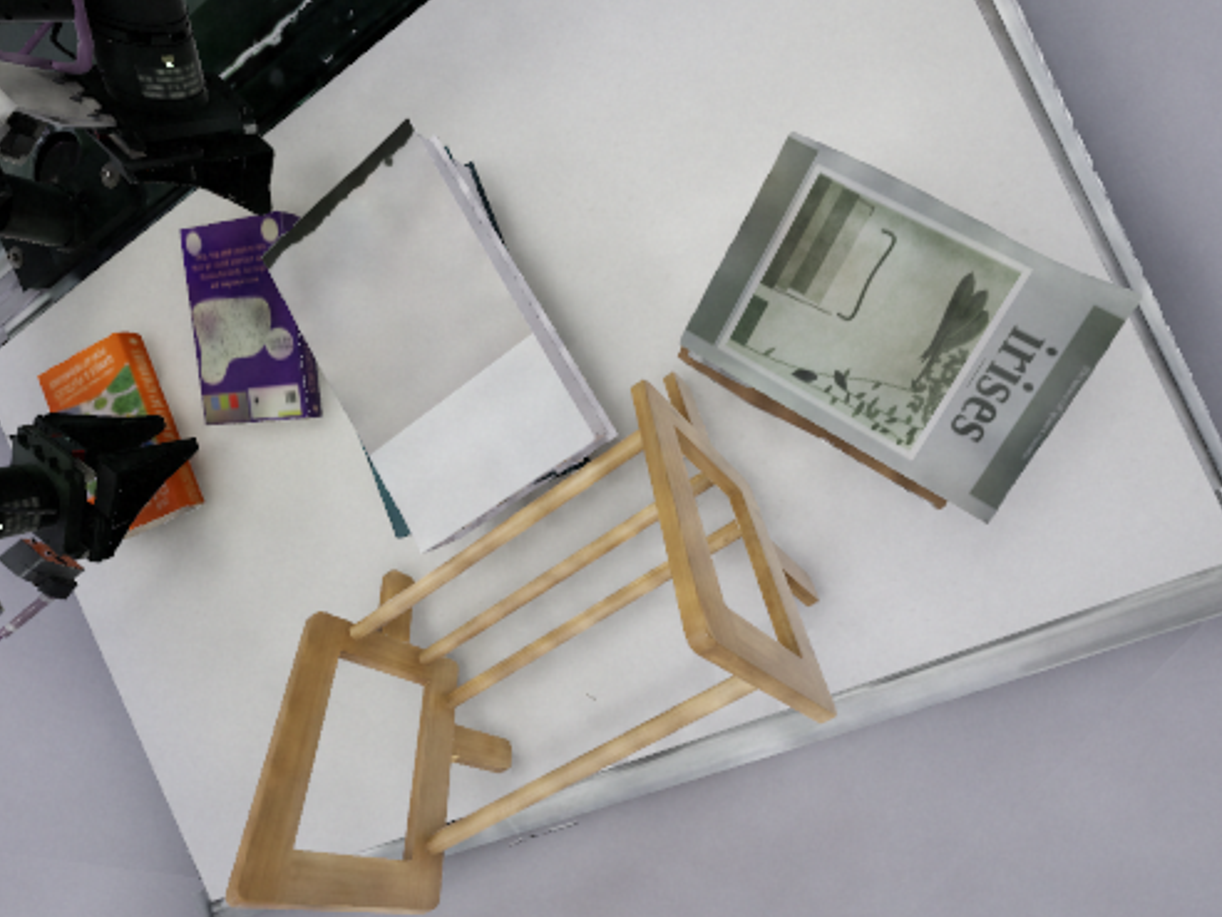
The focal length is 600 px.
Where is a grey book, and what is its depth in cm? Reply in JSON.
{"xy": [803, 309], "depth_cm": 37.2}
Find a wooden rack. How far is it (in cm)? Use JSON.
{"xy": [309, 873], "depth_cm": 39.0}
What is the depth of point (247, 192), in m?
0.514
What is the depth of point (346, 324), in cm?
46.1
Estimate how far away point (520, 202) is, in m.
0.533
